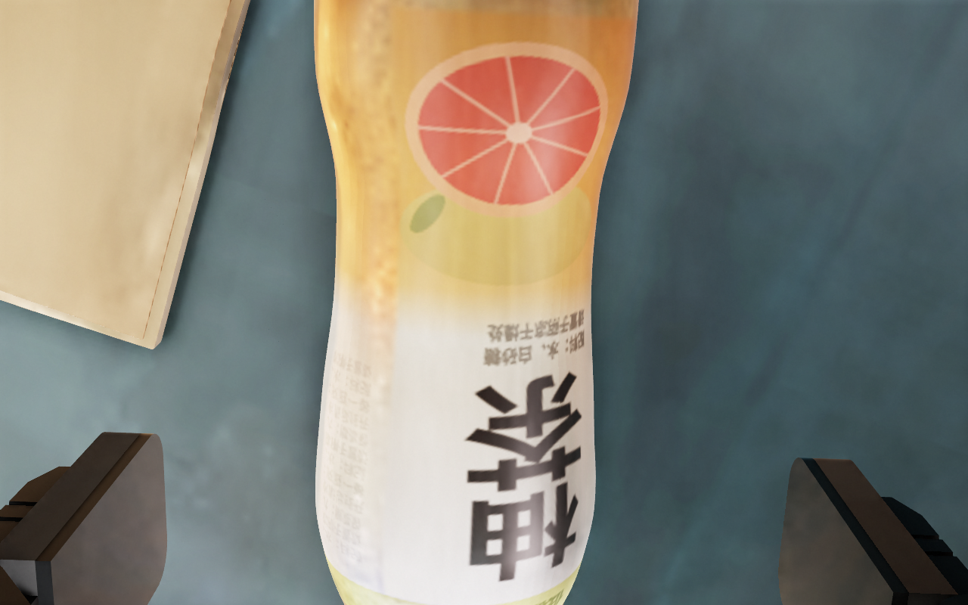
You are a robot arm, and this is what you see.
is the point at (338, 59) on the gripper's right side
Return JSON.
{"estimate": false}
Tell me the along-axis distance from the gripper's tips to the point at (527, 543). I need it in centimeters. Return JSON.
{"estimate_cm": 6.7}
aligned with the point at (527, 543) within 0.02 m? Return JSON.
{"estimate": false}
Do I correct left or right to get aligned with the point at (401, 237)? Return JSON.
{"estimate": "left"}
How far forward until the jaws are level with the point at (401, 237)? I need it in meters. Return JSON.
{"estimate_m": 0.069}
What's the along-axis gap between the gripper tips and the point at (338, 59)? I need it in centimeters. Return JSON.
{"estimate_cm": 7.4}
